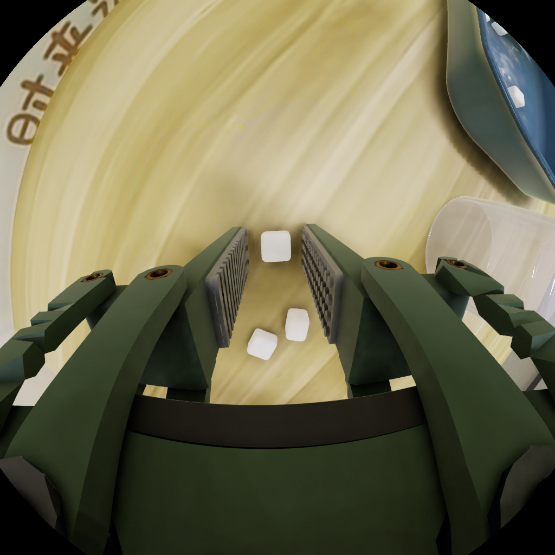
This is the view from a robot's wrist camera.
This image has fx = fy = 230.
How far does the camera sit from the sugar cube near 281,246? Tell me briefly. Somewhere near 4.9 inches.
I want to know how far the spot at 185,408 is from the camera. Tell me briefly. The depth is 0.8 inches.
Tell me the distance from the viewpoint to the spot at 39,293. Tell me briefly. 5.8 inches or so.
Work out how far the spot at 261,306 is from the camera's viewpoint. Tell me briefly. The camera is 5.9 inches from the spot at 261,306.
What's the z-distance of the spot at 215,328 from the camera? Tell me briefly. It's 2.3 inches away.
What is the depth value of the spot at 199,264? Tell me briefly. I'd estimate 2.4 inches.
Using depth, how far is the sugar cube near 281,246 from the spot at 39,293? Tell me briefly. About 9.7 inches, straight-line.
